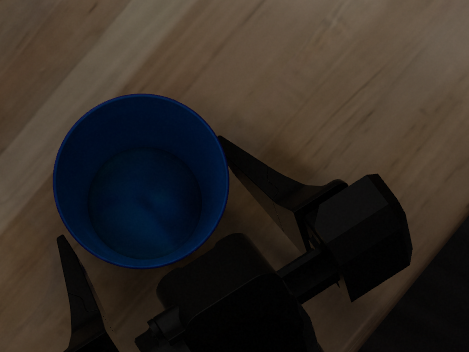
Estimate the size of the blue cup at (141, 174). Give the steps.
True size ≈ 8.5 cm
Edge pixels: (141, 94), (141, 269)
Apparent size = 269 − 94 = 175 px
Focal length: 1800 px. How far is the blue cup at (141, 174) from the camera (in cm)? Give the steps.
Depth = focal length × true size ÷ apparent size = 1800 × 8.5 ÷ 175 = 87.4 cm
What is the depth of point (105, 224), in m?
0.925
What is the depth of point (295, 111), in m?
0.936
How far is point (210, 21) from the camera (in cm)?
94.2
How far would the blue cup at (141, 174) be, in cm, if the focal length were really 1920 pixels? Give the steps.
Depth = focal length × true size ÷ apparent size = 1920 × 8.5 ÷ 175 = 93.3 cm
